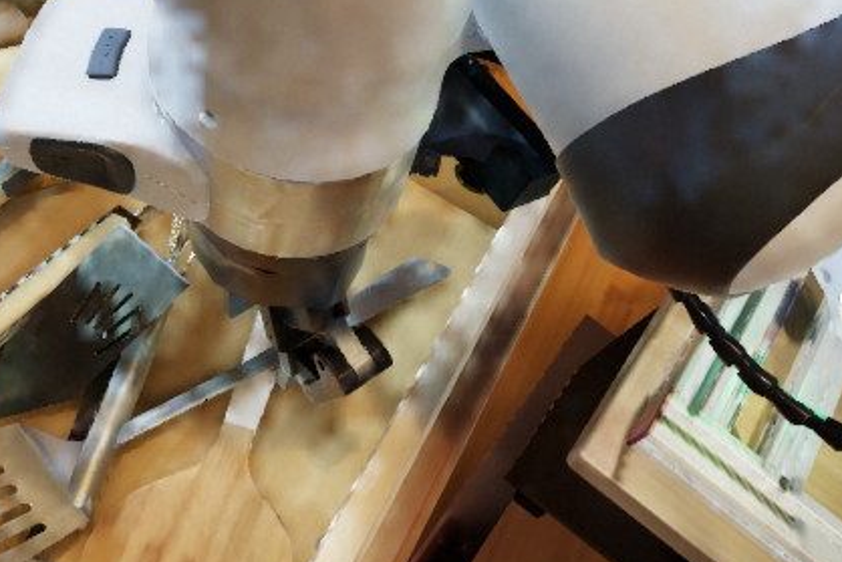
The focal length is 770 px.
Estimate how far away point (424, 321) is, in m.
0.493
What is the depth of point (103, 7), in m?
0.250
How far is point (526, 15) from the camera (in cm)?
19.9
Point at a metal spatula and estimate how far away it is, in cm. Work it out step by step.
Location: (59, 369)
Edge pixels: (25, 324), (86, 385)
Size in pixels = √((86 − 25)² + (385 − 324)²) = 86 px
Actual size ≈ 4.6 cm
Depth = focal length × actual size ÷ size in pixels = 770 × 4.6 ÷ 86 = 41.2 cm
